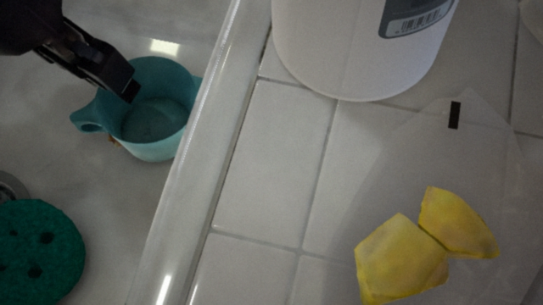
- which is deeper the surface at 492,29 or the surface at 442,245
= surface at 492,29
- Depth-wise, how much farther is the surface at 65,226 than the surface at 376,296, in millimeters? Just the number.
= 219
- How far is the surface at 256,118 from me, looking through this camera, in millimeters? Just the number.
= 395
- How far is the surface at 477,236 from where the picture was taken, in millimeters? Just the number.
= 341
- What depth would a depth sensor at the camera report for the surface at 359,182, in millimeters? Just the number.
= 374
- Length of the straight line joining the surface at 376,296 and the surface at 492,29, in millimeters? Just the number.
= 220
